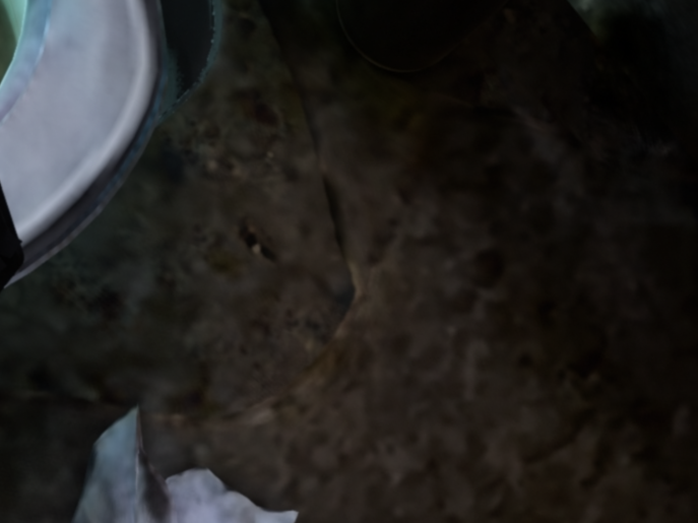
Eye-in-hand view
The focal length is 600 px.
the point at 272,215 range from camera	10.7 inches
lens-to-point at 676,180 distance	13.4 inches
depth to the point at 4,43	13.7 inches
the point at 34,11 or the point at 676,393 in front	The point at 34,11
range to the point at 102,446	9.0 inches
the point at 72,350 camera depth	9.7 inches
